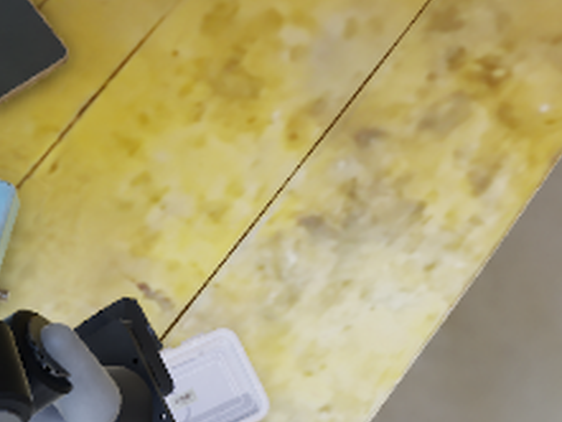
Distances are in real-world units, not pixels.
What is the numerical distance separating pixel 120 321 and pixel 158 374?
42 millimetres

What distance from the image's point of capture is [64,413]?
3.693ft

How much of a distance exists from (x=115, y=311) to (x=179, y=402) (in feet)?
0.312

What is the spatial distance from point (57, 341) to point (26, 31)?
1.177 feet

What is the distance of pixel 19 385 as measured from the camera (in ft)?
3.399

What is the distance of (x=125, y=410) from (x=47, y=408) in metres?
0.050

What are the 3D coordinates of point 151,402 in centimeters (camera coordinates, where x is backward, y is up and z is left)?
(-118.1, -12.2, 8.2)

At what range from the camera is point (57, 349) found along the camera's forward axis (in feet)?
3.583

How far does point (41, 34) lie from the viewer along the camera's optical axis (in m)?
1.379

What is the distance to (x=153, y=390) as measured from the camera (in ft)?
3.885

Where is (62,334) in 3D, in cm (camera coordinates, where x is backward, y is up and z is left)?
(-109.4, -7.2, 12.8)

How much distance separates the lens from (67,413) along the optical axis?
112.4 cm

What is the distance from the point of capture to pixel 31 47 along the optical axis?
1.375 meters

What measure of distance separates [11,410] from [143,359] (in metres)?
0.172

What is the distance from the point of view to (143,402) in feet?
3.844

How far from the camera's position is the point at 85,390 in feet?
3.650

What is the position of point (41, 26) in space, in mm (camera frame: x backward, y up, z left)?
(-1381, 136, 176)
